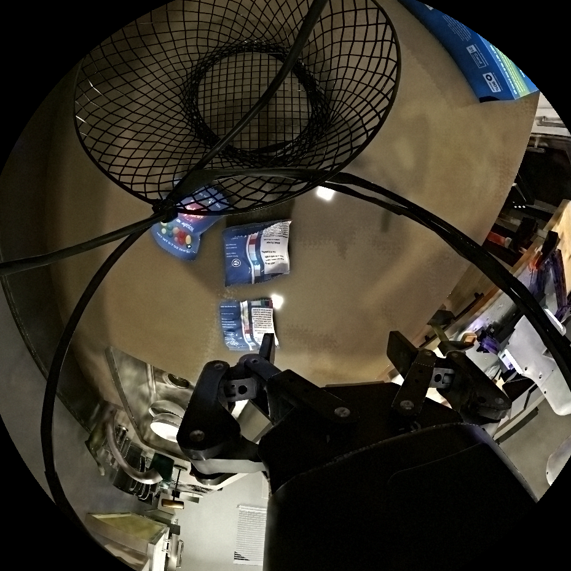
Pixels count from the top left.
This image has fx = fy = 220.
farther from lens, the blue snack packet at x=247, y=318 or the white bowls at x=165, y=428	the white bowls
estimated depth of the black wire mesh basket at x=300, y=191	9 cm
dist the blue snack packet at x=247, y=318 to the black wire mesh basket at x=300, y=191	19 cm
